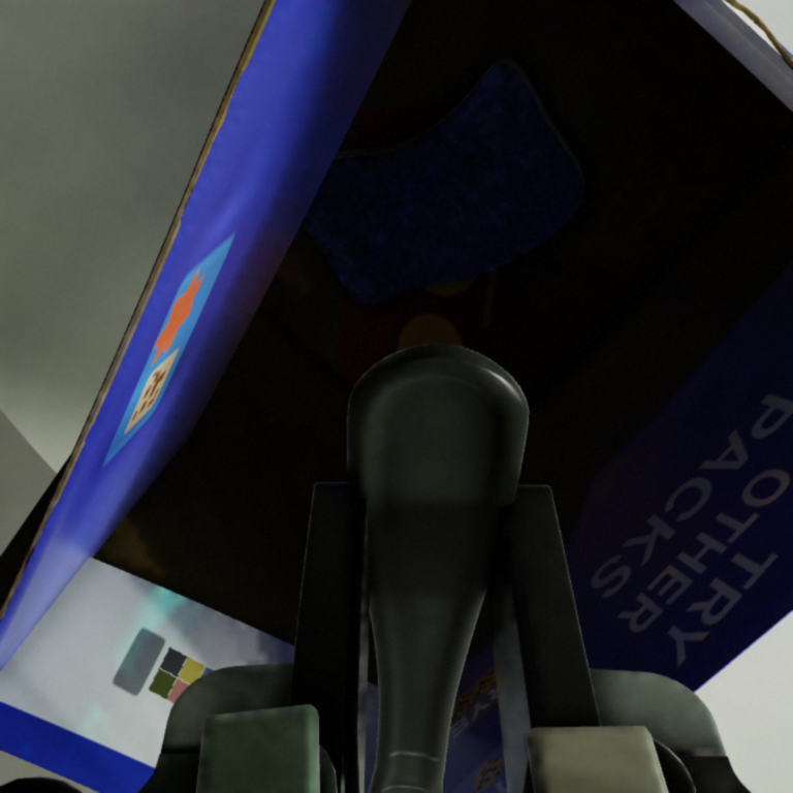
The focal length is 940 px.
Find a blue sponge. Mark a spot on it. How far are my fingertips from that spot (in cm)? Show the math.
Where the fingertips would meet: pixel (429, 540), depth ≈ 12.5 cm
Blue sponge: pixel (411, 224), depth ≈ 39.5 cm
Ahead = object depth - fingertip depth = 39.5 - 12.5 = 27.0 cm
Right of the fingertips ≈ 0.2 cm
Down from the fingertips ≈ -9.1 cm
Straight-line distance = √(ahead² + right² + down²) = √(27.0² + 0.2² + (-9.1)²) = 28.5 cm
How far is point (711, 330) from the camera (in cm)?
32.6
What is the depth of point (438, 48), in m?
0.378
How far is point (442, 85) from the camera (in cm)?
38.4
